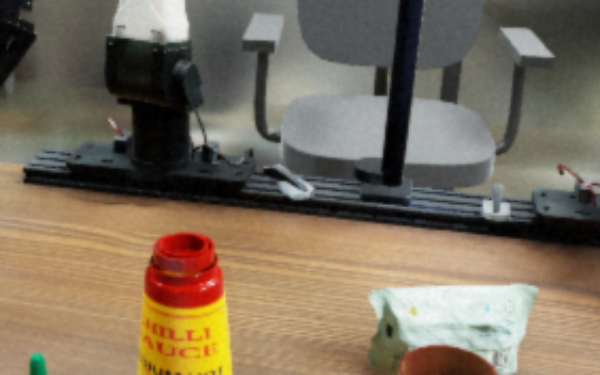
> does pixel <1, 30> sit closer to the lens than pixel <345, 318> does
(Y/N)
Y
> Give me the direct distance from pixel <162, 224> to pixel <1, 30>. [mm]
336
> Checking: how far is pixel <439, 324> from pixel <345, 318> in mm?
115
